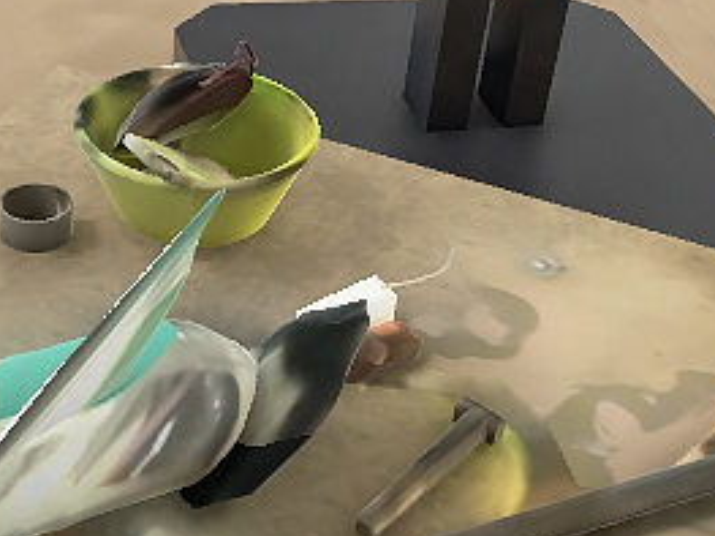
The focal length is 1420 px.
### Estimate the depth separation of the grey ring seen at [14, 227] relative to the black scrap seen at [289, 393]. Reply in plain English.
The range offset of the grey ring seen at [14, 227] beyond the black scrap seen at [289, 393] is 0.193 metres.

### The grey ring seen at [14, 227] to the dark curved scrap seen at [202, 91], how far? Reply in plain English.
The distance separating the grey ring seen at [14, 227] and the dark curved scrap seen at [202, 91] is roughly 0.176 metres.

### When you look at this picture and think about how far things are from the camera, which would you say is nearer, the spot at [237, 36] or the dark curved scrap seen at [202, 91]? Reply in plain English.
From the camera's viewpoint, the closer of the spot at [237, 36] and the dark curved scrap seen at [202, 91] is the dark curved scrap seen at [202, 91].

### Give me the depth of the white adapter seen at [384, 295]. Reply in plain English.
The camera sees the white adapter seen at [384, 295] at a depth of 0.993 metres.

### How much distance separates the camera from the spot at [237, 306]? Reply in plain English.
The scene depth at the spot at [237, 306] is 1.042 metres.

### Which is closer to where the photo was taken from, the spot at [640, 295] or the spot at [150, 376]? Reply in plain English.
In the depth comparison of the spot at [640, 295] and the spot at [150, 376], the closer one is the spot at [150, 376].

